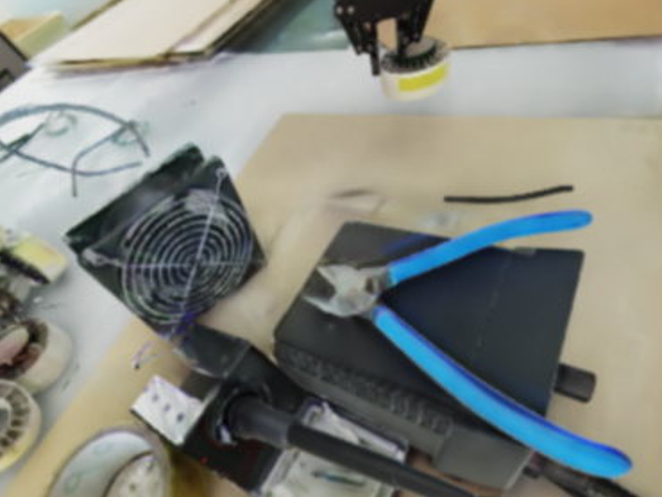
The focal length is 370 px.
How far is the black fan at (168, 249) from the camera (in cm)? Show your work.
Real size ≈ 12.2 cm
Endpoints: (109, 292), (239, 199)
Apparent size = √((239 − 109)² + (292 − 199)²) = 160 px
Depth = focal length × real size / apparent size = 370 × 12.2 / 160 = 28.2 cm
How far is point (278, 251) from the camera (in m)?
0.360
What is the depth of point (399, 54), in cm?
36.0
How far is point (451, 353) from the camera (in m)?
0.178
